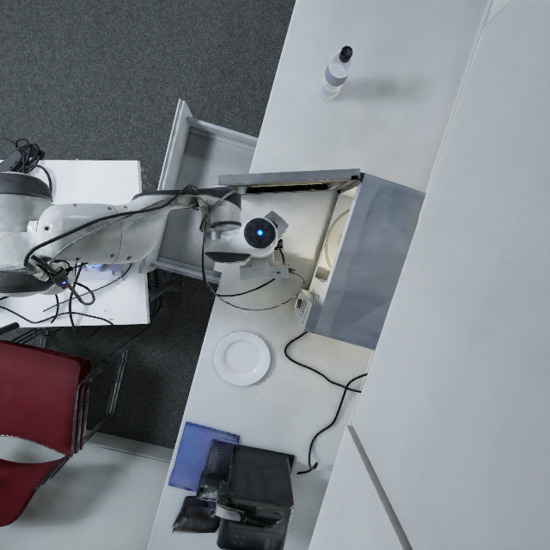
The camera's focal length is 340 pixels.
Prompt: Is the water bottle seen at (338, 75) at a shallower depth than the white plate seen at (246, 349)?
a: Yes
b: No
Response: a

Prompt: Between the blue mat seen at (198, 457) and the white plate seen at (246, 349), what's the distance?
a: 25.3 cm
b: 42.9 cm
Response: b

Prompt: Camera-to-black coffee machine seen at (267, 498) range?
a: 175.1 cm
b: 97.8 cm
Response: b

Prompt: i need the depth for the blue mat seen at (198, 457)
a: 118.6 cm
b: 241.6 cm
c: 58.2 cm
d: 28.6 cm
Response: a

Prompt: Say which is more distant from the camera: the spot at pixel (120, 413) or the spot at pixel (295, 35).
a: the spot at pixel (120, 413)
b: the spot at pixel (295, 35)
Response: a

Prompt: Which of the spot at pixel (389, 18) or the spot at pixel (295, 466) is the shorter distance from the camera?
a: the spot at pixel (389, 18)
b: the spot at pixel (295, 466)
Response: a

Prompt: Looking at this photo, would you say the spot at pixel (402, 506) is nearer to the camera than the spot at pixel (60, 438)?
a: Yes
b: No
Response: a

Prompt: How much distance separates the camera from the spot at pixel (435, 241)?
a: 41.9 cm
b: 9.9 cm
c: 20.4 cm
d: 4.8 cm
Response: a

